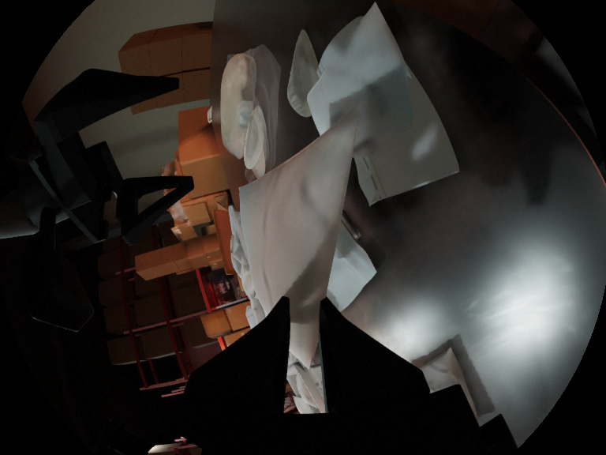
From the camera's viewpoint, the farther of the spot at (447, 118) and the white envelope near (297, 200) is the spot at (447, 118).
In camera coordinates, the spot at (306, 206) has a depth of 78 millimeters.
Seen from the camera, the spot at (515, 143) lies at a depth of 80 millimeters.
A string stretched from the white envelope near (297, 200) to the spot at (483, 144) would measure 139 millimeters.
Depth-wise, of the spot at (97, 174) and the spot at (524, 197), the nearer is the spot at (524, 197).
